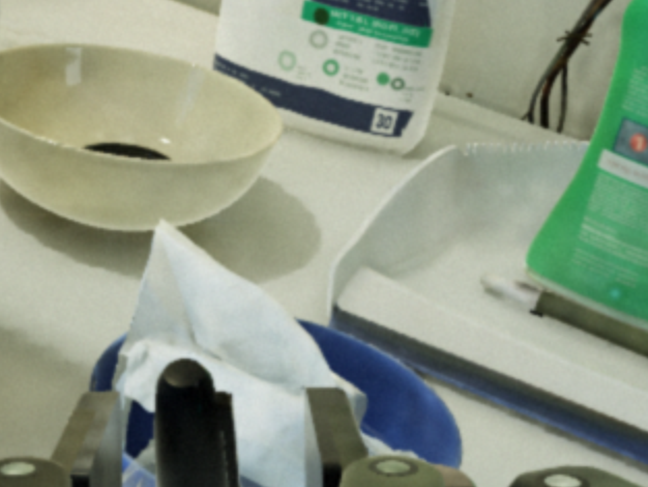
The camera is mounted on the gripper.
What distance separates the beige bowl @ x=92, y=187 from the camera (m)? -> The beige bowl @ x=92, y=187 sits about 0.476 meters away.
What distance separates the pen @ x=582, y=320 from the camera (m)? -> It's 0.520 meters away.
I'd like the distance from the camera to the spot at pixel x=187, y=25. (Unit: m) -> Roughly 0.834 meters from the viewpoint.
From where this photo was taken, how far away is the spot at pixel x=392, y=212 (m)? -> Roughly 0.536 meters.
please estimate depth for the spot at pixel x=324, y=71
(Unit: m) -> It's about 0.666 meters away.
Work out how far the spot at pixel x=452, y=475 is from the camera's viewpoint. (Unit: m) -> About 0.149 meters.
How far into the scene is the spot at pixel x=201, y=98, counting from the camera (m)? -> Its depth is about 0.590 meters.
